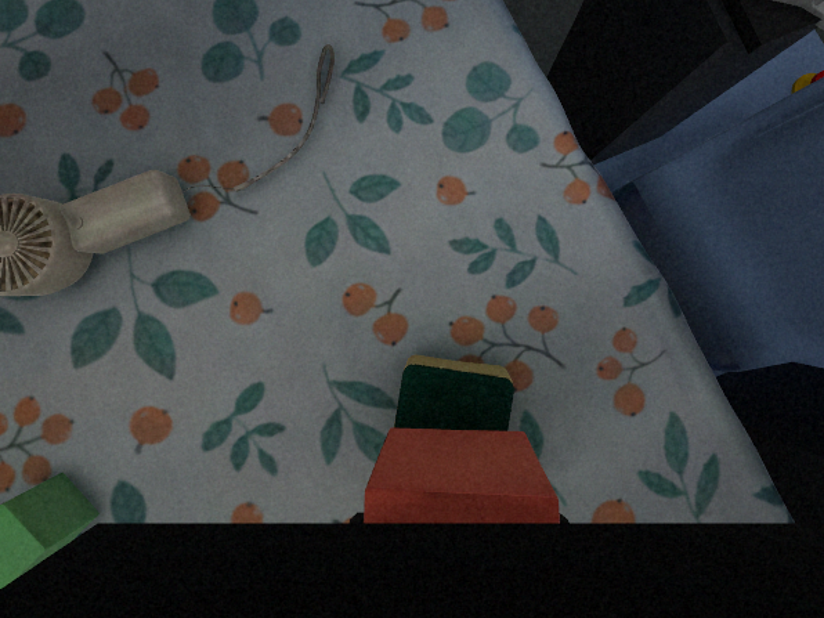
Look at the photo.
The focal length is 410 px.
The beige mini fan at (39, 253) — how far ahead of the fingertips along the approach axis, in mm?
Close to 60 mm.

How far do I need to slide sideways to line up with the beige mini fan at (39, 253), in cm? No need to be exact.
Close to 25 cm to the left.

